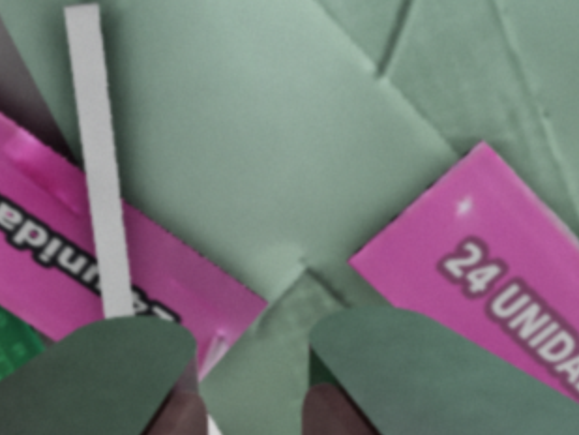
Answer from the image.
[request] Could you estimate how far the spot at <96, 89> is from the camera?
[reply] 0.266 meters.
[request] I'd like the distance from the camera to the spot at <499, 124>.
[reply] 0.283 meters.
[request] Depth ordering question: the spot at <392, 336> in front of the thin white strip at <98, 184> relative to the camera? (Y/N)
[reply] Y.
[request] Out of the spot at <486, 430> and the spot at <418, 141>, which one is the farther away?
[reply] The spot at <418, 141>.
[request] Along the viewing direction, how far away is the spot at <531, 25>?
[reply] 0.274 meters.
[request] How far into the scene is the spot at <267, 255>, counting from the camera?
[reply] 0.293 meters.
